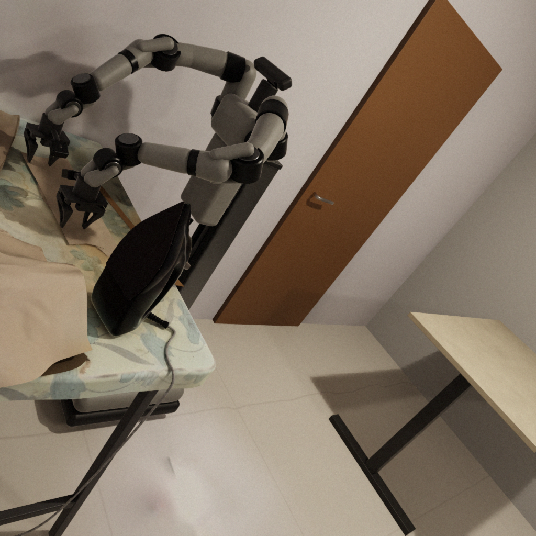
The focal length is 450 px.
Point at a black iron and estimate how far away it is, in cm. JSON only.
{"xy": [153, 255], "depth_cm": 89.6}
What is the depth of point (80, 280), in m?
0.842
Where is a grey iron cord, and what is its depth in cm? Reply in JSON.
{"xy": [99, 470], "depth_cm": 108.4}
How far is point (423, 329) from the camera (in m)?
2.266
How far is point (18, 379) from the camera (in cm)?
73.0
